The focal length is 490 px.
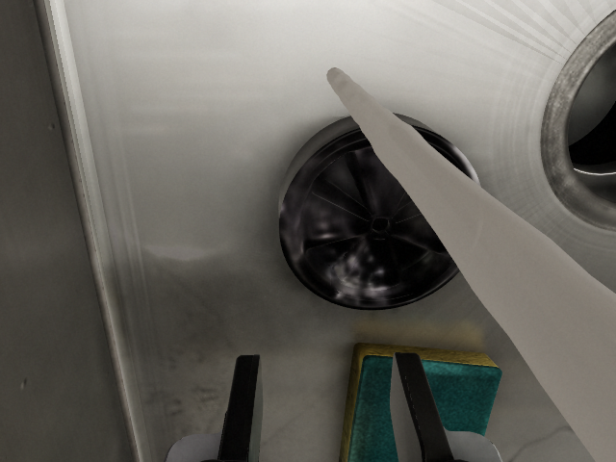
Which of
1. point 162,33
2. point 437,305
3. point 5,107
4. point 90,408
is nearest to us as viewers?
point 5,107

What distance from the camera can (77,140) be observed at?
0.691 feet

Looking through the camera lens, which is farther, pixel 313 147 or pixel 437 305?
pixel 437 305

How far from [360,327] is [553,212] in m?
0.111

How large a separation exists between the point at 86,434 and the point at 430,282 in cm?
17.1

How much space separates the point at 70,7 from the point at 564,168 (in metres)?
0.221

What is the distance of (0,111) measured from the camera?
0.532 ft

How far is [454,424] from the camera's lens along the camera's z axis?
0.264 metres

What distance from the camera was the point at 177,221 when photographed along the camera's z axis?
0.232 meters

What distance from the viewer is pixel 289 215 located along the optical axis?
0.661ft

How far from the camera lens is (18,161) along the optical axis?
0.565ft

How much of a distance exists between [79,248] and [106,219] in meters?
0.019

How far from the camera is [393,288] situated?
22.9cm

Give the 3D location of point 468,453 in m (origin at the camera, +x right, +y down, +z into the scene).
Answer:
(0.036, 0.050, 0.111)

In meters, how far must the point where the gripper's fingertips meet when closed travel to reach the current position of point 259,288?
0.108

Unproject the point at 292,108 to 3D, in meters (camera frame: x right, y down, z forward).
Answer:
(-0.007, -0.052, 0.211)

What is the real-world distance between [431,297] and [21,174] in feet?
0.629

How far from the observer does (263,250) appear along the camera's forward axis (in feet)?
0.787

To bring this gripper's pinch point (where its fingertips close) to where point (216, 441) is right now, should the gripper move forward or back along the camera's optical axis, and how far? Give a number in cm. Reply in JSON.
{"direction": "back", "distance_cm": 3.2}

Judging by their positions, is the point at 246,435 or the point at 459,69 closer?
the point at 246,435

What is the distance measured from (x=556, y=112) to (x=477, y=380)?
0.443 ft

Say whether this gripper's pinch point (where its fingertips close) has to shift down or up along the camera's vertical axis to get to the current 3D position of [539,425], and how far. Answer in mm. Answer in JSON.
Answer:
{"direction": "down", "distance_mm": 72}

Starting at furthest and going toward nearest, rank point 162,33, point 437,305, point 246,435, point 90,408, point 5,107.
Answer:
point 437,305 > point 90,408 > point 162,33 > point 5,107 > point 246,435

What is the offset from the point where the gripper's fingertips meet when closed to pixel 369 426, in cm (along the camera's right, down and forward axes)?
(2.7, 6.2, 11.9)

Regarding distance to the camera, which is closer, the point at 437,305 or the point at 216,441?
the point at 216,441

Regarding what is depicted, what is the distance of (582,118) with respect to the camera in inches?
13.61

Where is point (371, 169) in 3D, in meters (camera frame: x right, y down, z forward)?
(0.025, -0.024, 0.197)
